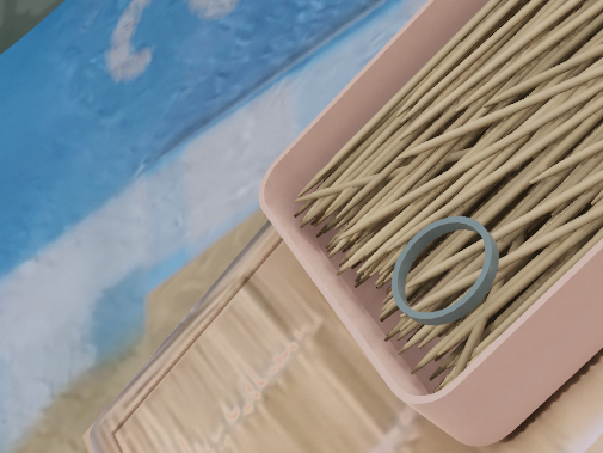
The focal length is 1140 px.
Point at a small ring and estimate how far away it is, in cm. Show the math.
Location: (488, 263)
Endpoints: (403, 312), (486, 229)
Apparent span = √((486 - 403)² + (312 - 229)²) = 117 px
Actual span ≈ 2.0 cm
Depth = focal length × actual span / apparent span = 1140 × 2.0 / 117 = 19.5 cm
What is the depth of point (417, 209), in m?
0.217
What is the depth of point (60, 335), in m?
0.311
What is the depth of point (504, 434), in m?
0.196
